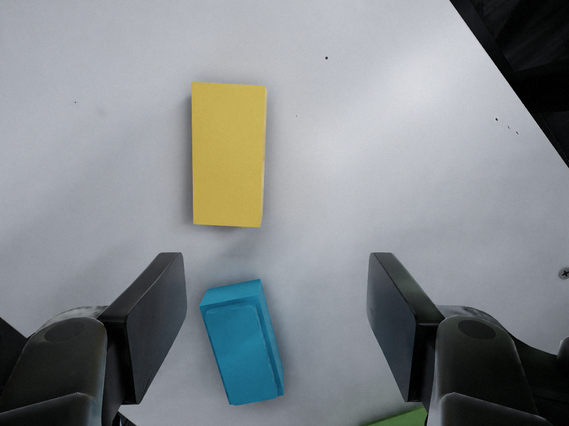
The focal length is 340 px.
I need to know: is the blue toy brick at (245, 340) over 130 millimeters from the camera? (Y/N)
Y
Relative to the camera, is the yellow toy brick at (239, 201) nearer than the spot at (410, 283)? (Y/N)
N
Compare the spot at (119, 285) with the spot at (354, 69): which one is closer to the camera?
the spot at (354, 69)
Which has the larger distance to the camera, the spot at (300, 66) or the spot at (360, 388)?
the spot at (360, 388)
